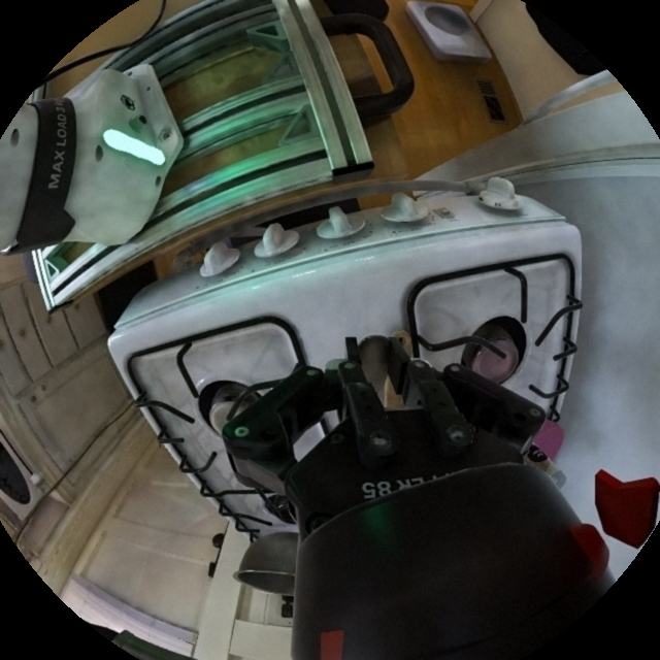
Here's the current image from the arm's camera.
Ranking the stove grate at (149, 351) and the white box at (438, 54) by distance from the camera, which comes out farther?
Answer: the white box
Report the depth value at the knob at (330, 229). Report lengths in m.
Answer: 0.251 metres
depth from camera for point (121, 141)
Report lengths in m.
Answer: 0.112 metres
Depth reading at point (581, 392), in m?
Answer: 0.306 metres
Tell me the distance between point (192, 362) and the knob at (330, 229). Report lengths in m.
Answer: 0.218 metres
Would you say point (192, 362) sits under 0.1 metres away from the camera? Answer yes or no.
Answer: no
